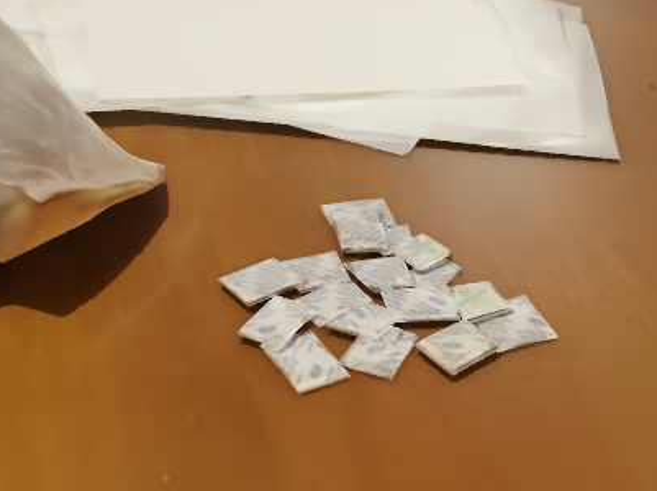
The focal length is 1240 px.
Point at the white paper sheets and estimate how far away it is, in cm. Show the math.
Position in the image: (126, 13)
Endpoints: (88, 37), (489, 29)
Size in pixels = sqrt((489 - 88)^2 + (37 - 29)^2) = 401 px
True size ≈ 28.7 cm
Distance = focal length * true size / size in pixels = 1240 * 28.7 / 401 = 88.7 cm
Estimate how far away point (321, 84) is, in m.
0.826
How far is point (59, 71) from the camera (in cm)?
80.2
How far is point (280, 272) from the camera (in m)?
0.673
